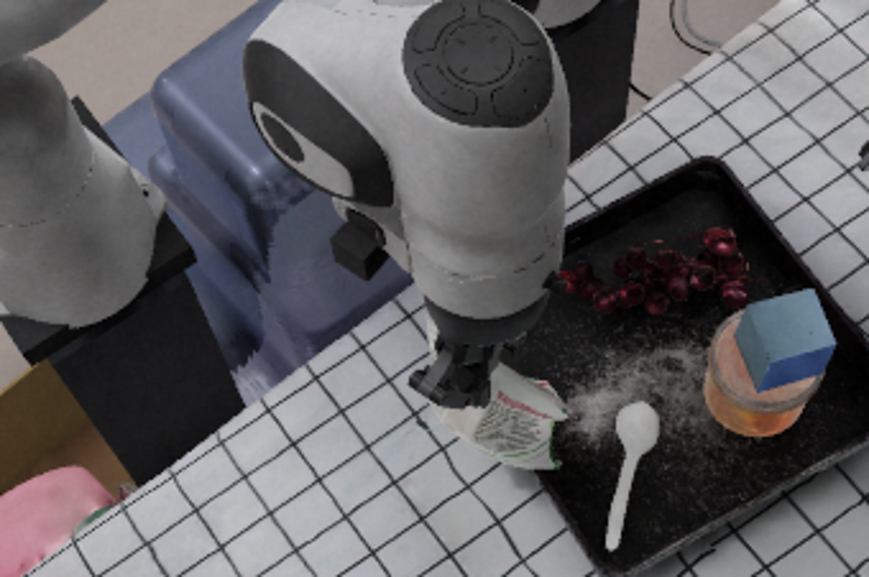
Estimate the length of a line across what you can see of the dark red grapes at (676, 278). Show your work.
Real span ≈ 13.6 cm
Edge pixels: (583, 300), (748, 262)
Span in pixels = √((748 - 583)² + (300 - 262)²) = 169 px
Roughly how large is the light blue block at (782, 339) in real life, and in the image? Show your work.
Real span ≈ 6.6 cm
Edge pixels: (741, 352), (828, 326)
Span in pixels = √((828 - 741)² + (352 - 326)²) = 91 px
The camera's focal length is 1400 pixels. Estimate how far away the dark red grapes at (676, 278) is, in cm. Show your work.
Depth = focal length · real span / span in pixels = 1400 · 13.6 / 169 = 112.7 cm
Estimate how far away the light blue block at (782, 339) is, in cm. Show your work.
Depth = focal length · real span / span in pixels = 1400 · 6.6 / 91 = 101.5 cm
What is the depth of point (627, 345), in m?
1.15
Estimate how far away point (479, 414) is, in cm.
95.8
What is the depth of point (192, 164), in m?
1.32
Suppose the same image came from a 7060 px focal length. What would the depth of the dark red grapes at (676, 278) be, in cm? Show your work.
Depth = focal length · real span / span in pixels = 7060 · 13.6 / 169 = 568.1 cm
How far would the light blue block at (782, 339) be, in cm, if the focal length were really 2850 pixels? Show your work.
Depth = focal length · real span / span in pixels = 2850 · 6.6 / 91 = 206.7 cm
